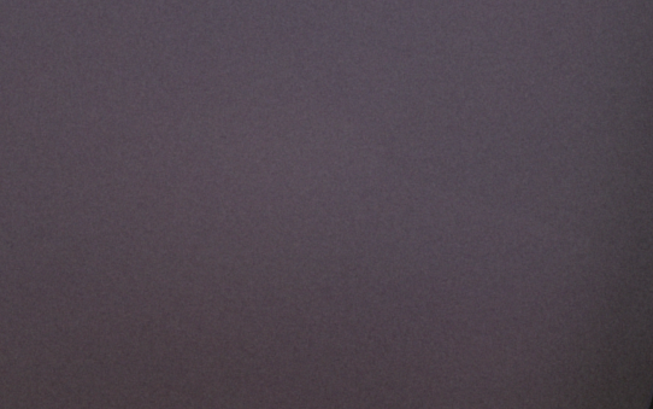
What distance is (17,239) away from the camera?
565 mm

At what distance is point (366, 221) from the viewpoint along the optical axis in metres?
0.586

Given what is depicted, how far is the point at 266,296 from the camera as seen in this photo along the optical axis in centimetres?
62.3

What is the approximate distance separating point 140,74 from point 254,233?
139mm

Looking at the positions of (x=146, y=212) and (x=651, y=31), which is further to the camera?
(x=146, y=212)

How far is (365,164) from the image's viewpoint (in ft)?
1.817

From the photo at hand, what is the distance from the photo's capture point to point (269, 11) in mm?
478

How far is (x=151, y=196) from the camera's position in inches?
21.78

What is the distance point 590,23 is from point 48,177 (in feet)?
1.113

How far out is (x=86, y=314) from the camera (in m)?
0.616

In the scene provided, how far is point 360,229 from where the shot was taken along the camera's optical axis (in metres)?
0.590

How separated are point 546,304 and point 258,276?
22.8 cm

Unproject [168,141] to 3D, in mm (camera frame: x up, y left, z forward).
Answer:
(38, 95, 528)

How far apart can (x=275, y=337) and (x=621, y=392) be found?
0.326 metres

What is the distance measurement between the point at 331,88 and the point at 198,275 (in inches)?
6.85

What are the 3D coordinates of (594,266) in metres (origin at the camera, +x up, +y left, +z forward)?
(-0.047, -0.204, 0.639)

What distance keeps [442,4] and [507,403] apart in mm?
397

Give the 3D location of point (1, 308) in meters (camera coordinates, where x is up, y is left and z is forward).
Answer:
(-0.071, 0.221, 0.603)

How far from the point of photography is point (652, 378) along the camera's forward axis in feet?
2.434

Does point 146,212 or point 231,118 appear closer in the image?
point 231,118
